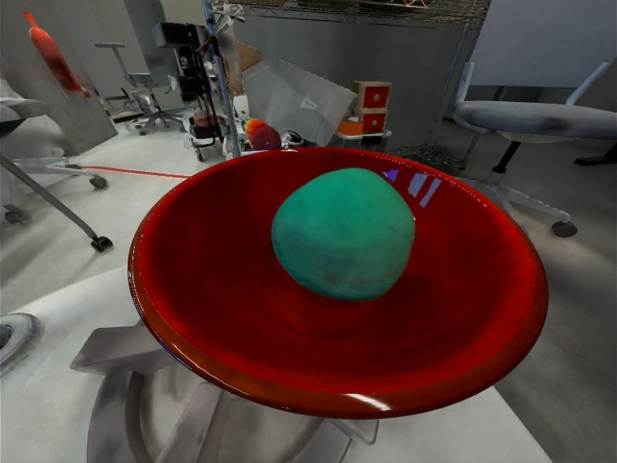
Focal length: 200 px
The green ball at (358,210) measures 5.8cm across.
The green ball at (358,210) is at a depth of 7.3cm.
